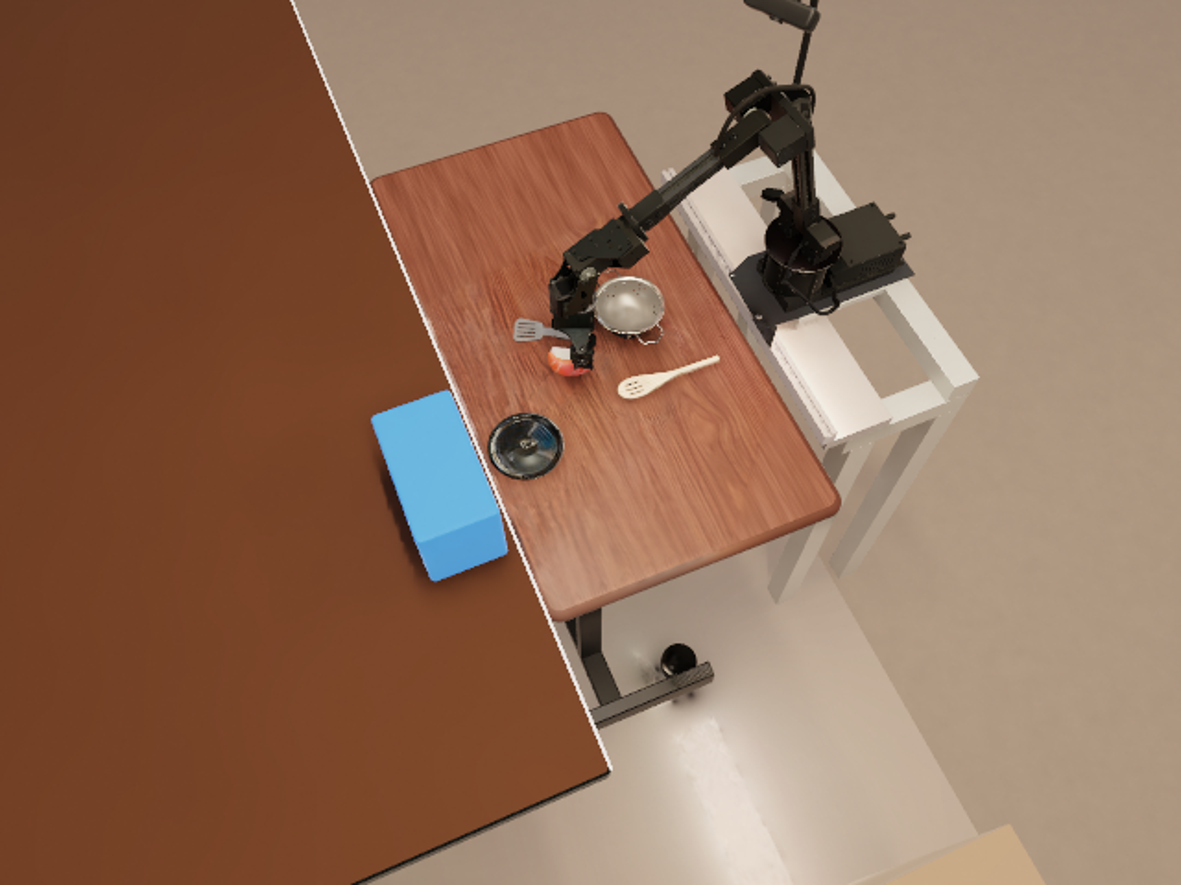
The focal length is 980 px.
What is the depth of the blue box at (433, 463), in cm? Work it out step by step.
True size ≈ 19.1 cm
Endpoints: (409, 402), (473, 567)
Size in pixels = √((473 - 409)² + (567 - 402)²) = 177 px
Distance = focal length × true size / size in pixels = 980 × 19.1 / 177 = 105.8 cm
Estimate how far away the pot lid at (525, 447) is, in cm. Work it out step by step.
True size ≈ 9.9 cm
Endpoints: (487, 447), (564, 447)
Size in pixels = 564 - 487 = 77 px
Distance = focal length × true size / size in pixels = 980 × 9.9 / 77 = 126.0 cm
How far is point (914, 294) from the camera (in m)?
1.399
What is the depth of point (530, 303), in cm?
136.9
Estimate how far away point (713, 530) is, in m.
1.203
